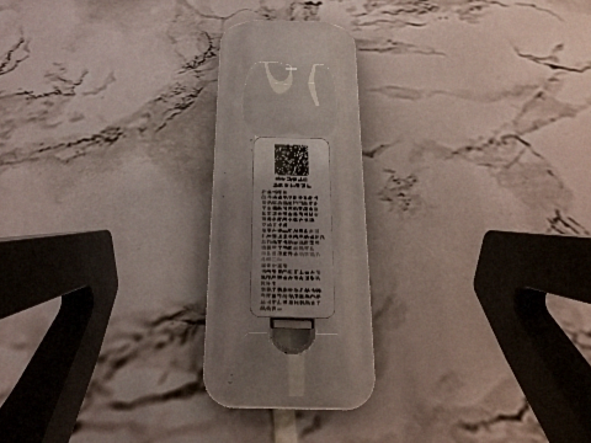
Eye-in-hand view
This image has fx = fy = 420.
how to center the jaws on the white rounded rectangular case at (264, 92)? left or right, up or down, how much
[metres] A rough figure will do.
0.01 m left and 0.03 m up
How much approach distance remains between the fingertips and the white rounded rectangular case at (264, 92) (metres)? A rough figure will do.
0.07 m
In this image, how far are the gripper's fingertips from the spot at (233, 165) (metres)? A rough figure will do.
0.06 m
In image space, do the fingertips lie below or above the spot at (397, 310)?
above
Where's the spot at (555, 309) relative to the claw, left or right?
right
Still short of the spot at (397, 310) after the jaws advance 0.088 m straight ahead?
no
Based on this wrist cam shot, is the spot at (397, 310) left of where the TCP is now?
no
